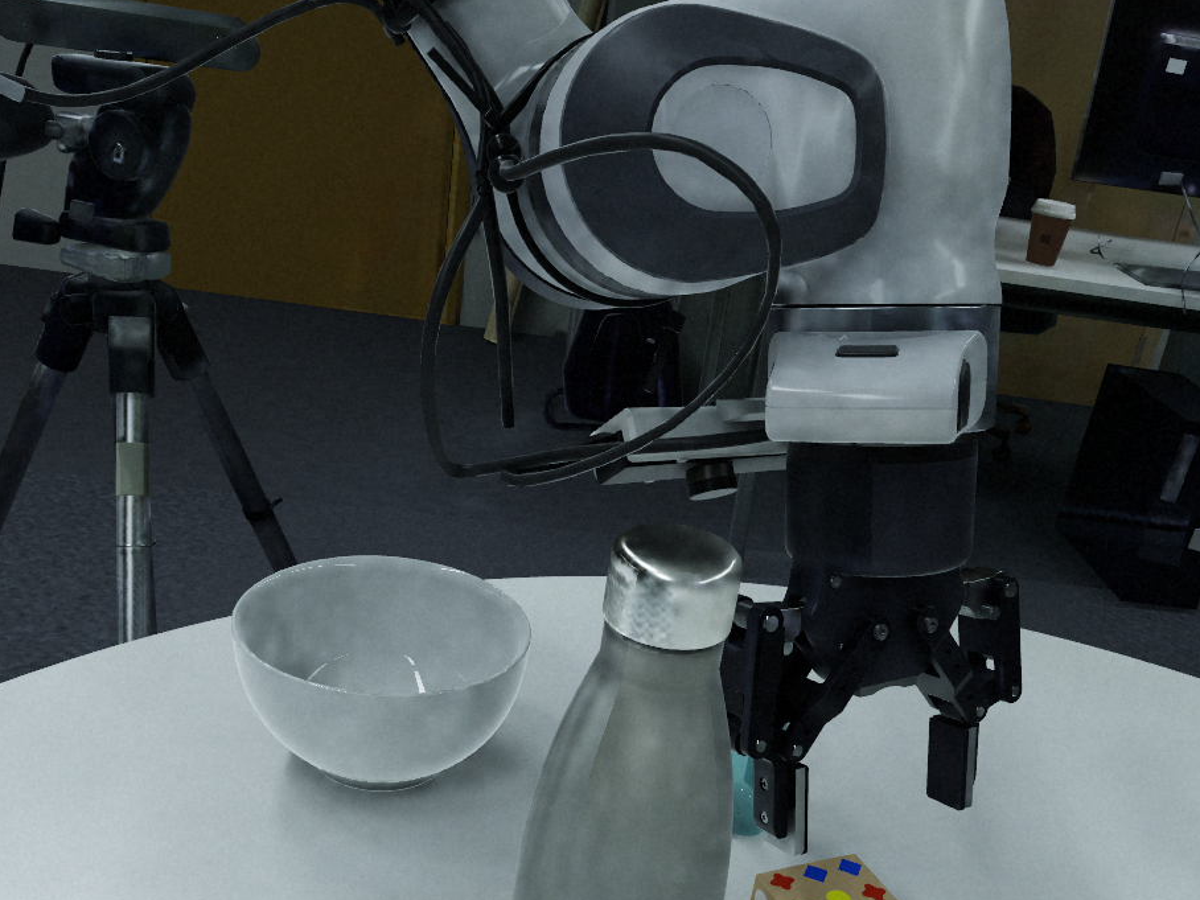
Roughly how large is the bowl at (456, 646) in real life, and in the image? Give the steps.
Real size ≈ 13.8 cm
Edges: (239, 673), (524, 673)
Size in pixels = 524 - 239 = 285 px
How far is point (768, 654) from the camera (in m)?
0.47
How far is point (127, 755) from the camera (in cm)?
65.7
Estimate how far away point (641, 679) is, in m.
0.36
